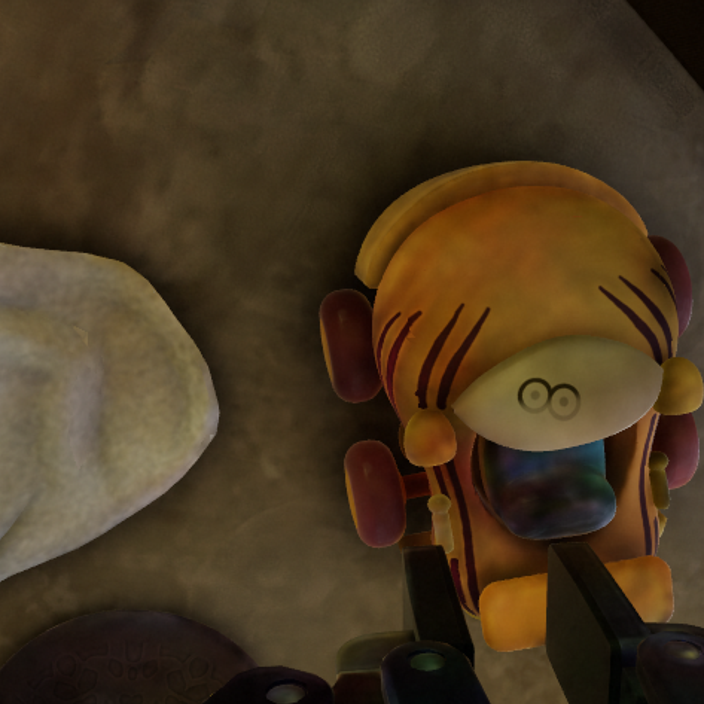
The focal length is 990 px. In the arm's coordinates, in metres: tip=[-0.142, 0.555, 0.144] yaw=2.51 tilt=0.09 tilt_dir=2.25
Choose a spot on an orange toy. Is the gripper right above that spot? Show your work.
Orange toy: pixel (539, 305)
Where the gripper would land: (382, 404)
Gap right in the image ≈ 0.027 m
Gap up in the image ≈ 0.039 m
Image right, in the arm's axes = (cos(yaw), sin(yaw)) = (cos(2.51), sin(2.51)) = (-0.807, 0.590)
Image up, in the arm's axes = (-sin(yaw), cos(yaw)) = (-0.590, -0.807)
Move = gap right × image right + gap up × image up = 0.027 × (-0.807, 0.590) + 0.039 × (-0.590, -0.807) = (-0.045, -0.016) m
Goal = tip + move = (-0.142, 0.555) + (-0.045, -0.016) = (-0.187, 0.539) m
Distance to move = √((-0.045)² + (-0.016)²) = 0.048 m
Lined up (within 0.02 m)? 0.048 ≥ 0.02, so no
